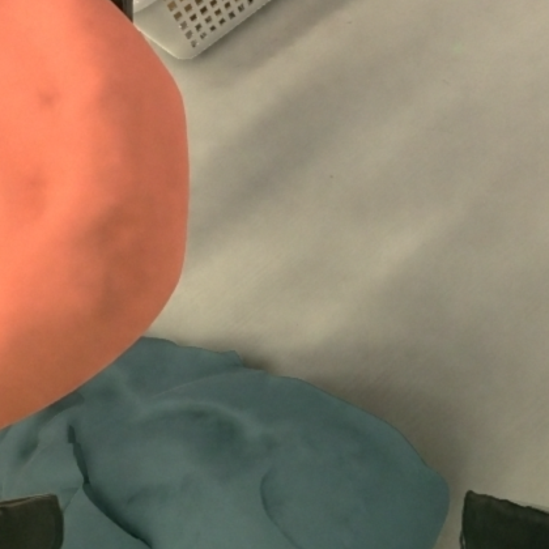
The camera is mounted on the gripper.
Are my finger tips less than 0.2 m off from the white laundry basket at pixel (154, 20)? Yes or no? no
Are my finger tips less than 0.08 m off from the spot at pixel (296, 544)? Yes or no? no
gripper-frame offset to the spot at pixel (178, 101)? left: 0.025 m, up: 0.064 m and forward: 0.068 m
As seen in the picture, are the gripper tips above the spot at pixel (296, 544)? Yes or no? yes
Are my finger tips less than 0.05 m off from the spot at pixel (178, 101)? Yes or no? no
